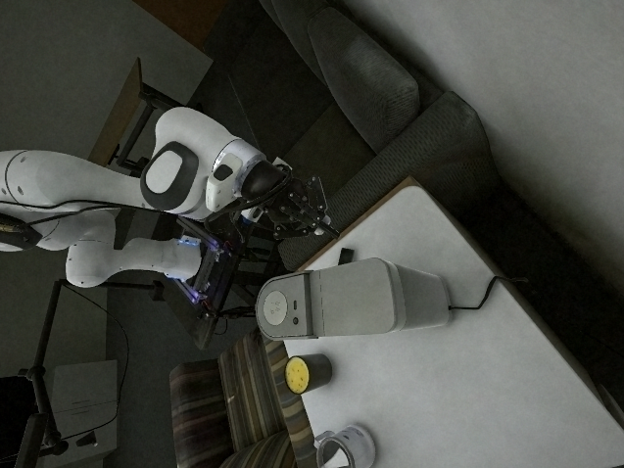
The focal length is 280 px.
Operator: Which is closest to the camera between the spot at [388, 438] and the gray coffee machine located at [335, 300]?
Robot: The gray coffee machine located at [335, 300]
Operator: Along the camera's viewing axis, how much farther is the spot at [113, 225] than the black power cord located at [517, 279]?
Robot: Roughly 14.2 inches
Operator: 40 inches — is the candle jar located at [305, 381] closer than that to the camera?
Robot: Yes
